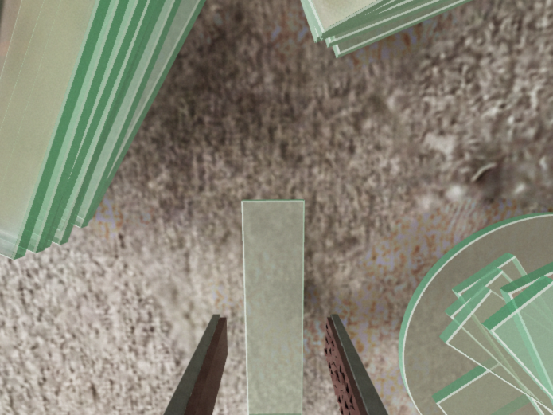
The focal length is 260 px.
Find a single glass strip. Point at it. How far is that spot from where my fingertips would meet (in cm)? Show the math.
Where the fingertips would meet: pixel (275, 337), depth ≈ 11.9 cm
Single glass strip: pixel (276, 364), depth ≈ 13.3 cm
Forward = object depth - fingertip depth = 13.3 - 11.9 = 1.4 cm
Right of the fingertips ≈ 0.1 cm
Down from the fingertips ≈ 2.2 cm
Total distance = √(forward² + right² + down²) = √(1.4² + 0.1² + 2.2²) = 2.6 cm
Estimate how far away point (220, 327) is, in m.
0.109
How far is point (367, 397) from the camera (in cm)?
7.5
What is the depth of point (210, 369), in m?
0.088
